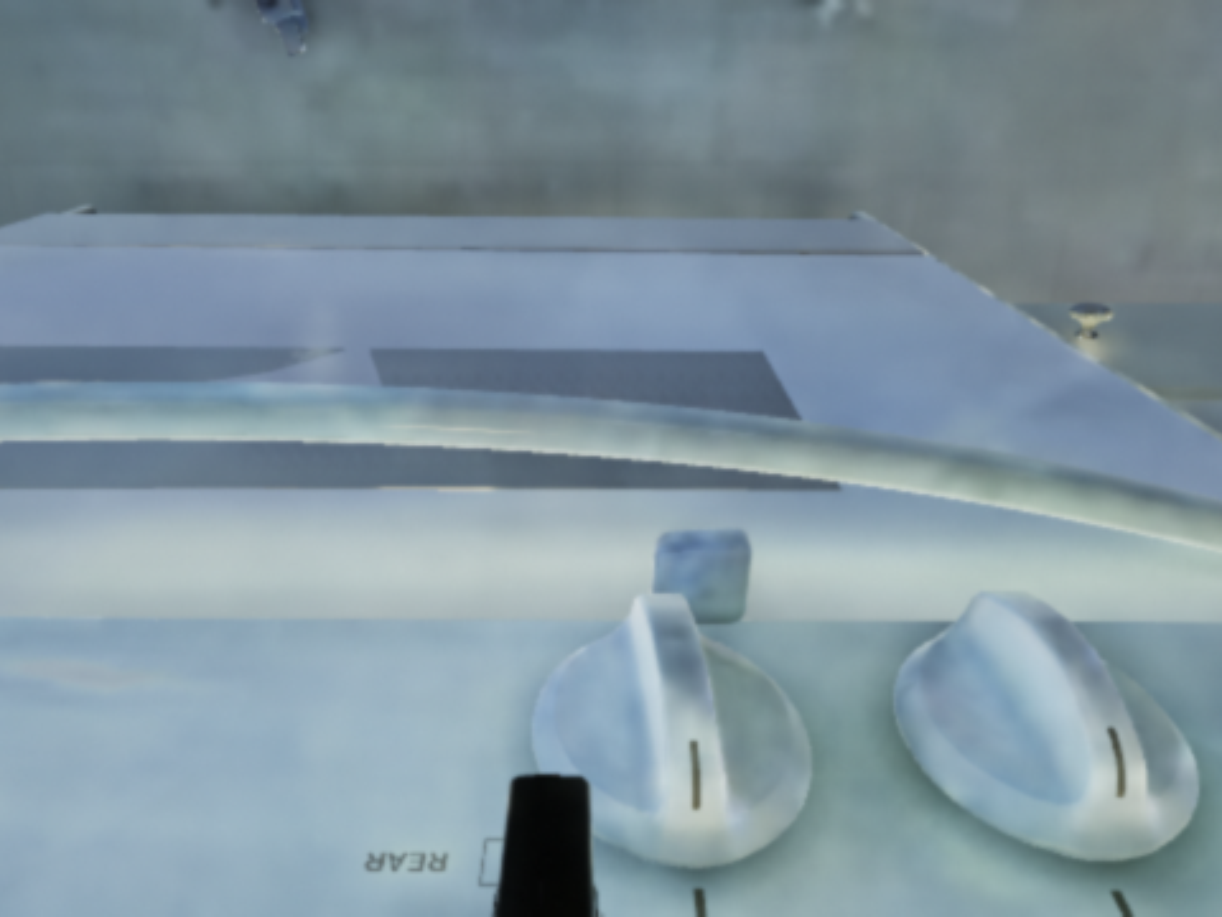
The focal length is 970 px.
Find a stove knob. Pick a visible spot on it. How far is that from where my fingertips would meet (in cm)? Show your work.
Where the fingertips would meet: pixel (550, 823), depth ~ 14.7 cm
Stove knob: pixel (706, 780), depth ~ 16.8 cm
Forward = object depth - fingertip depth = 16.8 - 14.7 = 2.1 cm
Right of the fingertips ~ 2.6 cm
Down from the fingertips ~ 0.0 cm
Total distance = sqrt(forward**2 + right**2 + down**2) = sqrt(2.1**2 + 2.6**2 + 0.0**2) = 3.3 cm
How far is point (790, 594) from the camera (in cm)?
27.0
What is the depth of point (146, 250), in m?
0.683
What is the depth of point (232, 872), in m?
0.177
